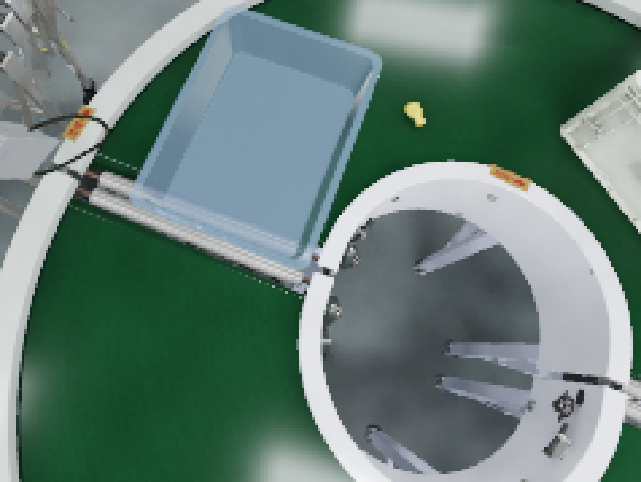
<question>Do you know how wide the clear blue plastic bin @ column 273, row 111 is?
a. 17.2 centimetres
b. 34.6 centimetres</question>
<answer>b</answer>
